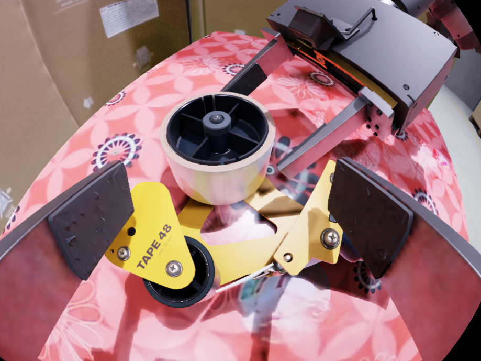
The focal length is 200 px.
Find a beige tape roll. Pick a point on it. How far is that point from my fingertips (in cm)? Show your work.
Where the fingertips would meet: pixel (230, 187), depth ≈ 7.9 cm
Beige tape roll: pixel (254, 170), depth ≈ 13.0 cm
Ahead = object depth - fingertip depth = 13.0 - 7.9 = 5.1 cm
Right of the fingertips ≈ 1.8 cm
Down from the fingertips ≈ -0.8 cm
Straight-line distance = √(ahead² + right² + down²) = √(5.1² + 1.8² + (-0.8)²) = 5.5 cm
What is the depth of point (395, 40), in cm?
7.7
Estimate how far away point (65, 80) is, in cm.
36.8
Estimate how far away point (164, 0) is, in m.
0.518
